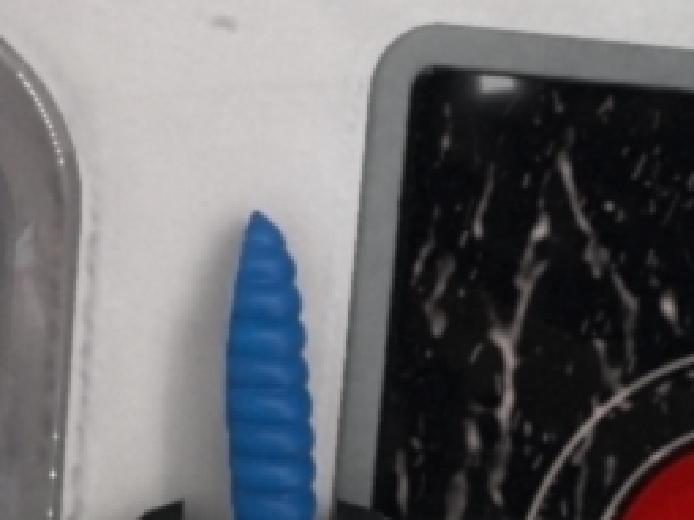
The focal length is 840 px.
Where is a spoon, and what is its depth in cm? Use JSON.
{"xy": [249, 349], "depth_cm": 13.5}
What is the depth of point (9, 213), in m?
0.147
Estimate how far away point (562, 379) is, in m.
0.163
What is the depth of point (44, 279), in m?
0.145
